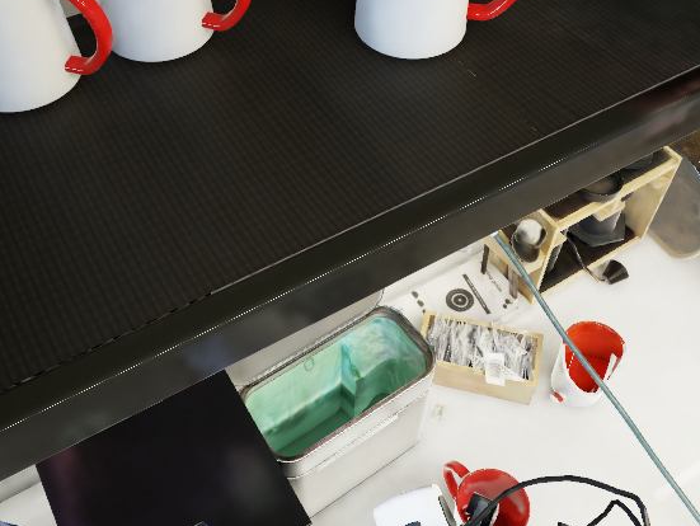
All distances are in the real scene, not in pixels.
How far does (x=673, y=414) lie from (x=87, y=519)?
0.834 meters

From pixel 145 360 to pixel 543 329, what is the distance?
2.921 ft

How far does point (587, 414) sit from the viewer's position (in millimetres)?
1109

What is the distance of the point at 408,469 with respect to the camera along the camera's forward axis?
105.6cm

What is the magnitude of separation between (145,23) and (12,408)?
294mm

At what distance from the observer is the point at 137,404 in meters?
0.436

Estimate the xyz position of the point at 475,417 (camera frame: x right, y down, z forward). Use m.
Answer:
(0.184, 0.227, 1.104)

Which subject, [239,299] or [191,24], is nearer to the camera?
[239,299]

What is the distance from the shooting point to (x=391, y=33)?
562 millimetres

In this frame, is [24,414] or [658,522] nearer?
[24,414]

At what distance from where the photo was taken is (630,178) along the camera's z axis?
3.695ft

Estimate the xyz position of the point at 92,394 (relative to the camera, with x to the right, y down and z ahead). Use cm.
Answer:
(-14.0, 7.1, 40.4)

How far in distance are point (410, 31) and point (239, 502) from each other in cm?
44.3

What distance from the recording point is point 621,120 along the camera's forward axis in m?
0.535

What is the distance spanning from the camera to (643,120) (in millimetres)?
537

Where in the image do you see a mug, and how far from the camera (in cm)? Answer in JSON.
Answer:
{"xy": [12, 9], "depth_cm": 48.1}

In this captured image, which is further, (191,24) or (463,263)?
(463,263)

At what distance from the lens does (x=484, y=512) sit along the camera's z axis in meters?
0.688
